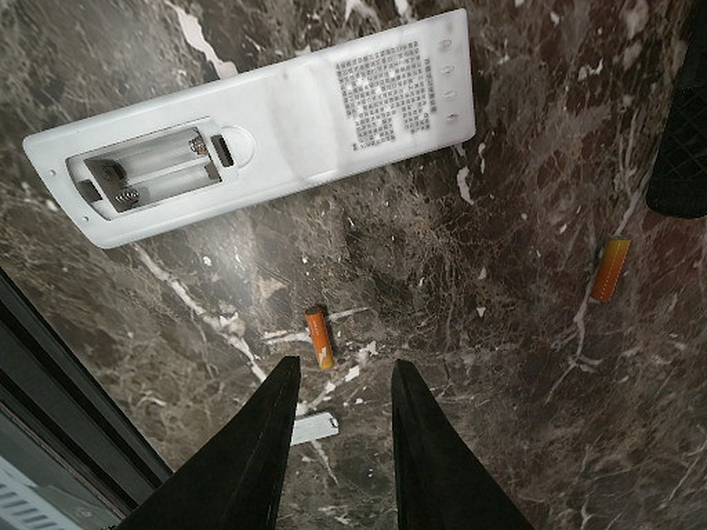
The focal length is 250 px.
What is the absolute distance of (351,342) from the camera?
0.560 feet

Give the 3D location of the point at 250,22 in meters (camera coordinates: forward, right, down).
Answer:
(0.104, -0.042, -0.099)

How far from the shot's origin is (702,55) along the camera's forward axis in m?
0.119

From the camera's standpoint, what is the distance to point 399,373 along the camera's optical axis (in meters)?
0.086

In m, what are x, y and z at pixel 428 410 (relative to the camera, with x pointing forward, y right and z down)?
(0.069, 0.021, 0.040)

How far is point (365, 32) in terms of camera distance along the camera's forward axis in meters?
0.109

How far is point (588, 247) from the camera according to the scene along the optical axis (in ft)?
0.530

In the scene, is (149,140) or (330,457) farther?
(330,457)

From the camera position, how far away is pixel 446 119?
10.9cm

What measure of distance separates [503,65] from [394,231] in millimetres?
92

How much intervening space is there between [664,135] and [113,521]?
0.467 m

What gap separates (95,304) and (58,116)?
0.094 metres

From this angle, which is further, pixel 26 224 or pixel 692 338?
pixel 692 338

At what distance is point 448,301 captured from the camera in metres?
0.166

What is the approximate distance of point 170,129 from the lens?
0.098m

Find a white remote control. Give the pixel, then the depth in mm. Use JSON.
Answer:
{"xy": [240, 134], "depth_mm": 102}

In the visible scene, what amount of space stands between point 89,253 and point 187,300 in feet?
0.167

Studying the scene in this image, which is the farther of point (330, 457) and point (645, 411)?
point (645, 411)
